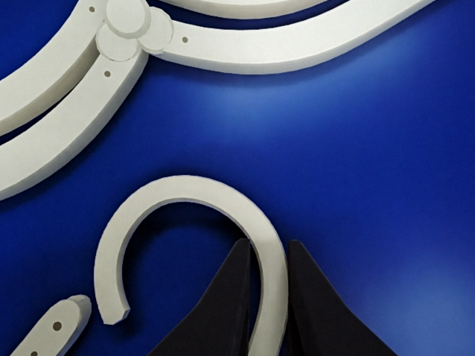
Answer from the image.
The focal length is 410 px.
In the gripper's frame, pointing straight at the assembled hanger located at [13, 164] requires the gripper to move up.
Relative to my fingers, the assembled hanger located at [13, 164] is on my left.
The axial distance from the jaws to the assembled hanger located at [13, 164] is 0.018 meters.
